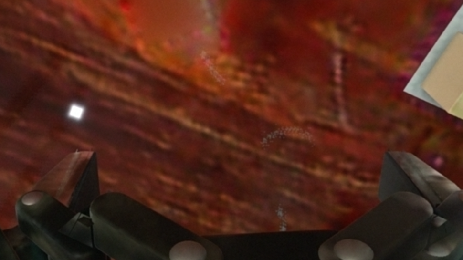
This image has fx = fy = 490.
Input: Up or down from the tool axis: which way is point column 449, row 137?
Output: down
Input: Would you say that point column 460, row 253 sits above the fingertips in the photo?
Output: no
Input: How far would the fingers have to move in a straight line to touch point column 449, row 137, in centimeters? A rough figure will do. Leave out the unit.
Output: 12
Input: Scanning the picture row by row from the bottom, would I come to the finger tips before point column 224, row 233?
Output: no
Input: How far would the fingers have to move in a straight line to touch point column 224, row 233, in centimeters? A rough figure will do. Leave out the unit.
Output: 9
